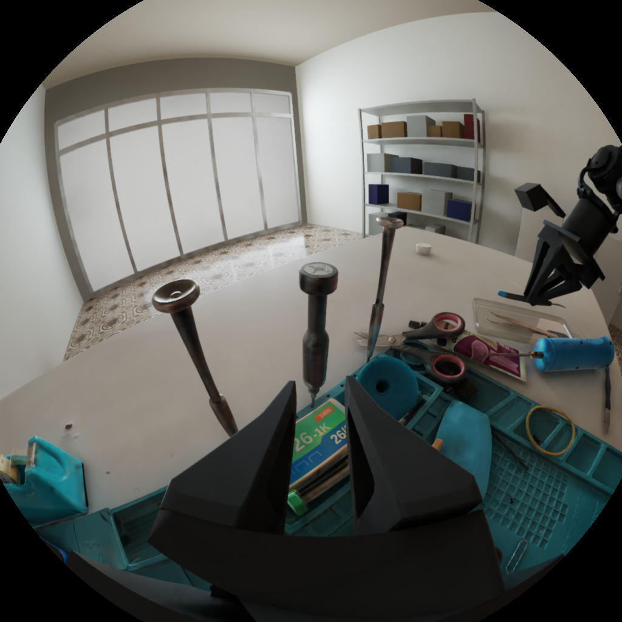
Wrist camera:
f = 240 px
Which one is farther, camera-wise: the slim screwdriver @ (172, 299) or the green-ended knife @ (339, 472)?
green-ended knife

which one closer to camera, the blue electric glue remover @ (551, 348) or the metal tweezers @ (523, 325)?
blue electric glue remover

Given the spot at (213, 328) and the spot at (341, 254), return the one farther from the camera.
spot at (341, 254)

